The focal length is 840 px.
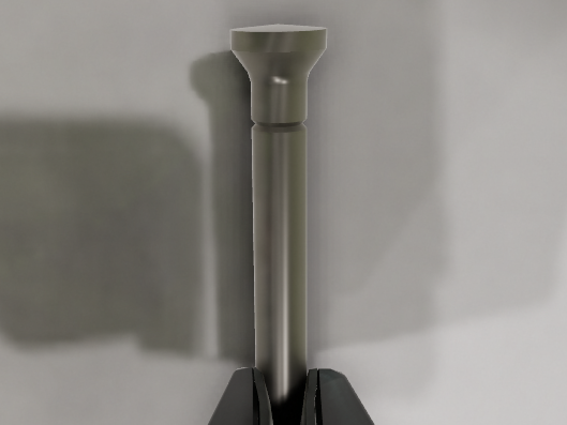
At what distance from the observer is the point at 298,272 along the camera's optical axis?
93 mm

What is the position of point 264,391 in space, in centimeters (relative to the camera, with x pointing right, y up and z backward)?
(-0.2, -2.0, -9.1)

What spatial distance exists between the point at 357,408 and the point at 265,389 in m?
0.010

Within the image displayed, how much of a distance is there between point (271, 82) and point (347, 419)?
35 millimetres

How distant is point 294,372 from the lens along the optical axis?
0.096 m

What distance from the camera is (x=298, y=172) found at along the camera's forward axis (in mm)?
90

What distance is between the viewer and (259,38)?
0.273 ft

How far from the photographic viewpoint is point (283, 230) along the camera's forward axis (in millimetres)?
91

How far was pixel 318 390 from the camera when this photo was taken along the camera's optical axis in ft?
0.305

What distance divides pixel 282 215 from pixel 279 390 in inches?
0.82

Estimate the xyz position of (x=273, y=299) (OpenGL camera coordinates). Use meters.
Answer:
(-0.001, -0.010, -0.093)

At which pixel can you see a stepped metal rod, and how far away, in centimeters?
[275, 225], 9.0 centimeters

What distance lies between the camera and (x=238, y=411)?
0.087 metres

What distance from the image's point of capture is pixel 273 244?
0.299 ft
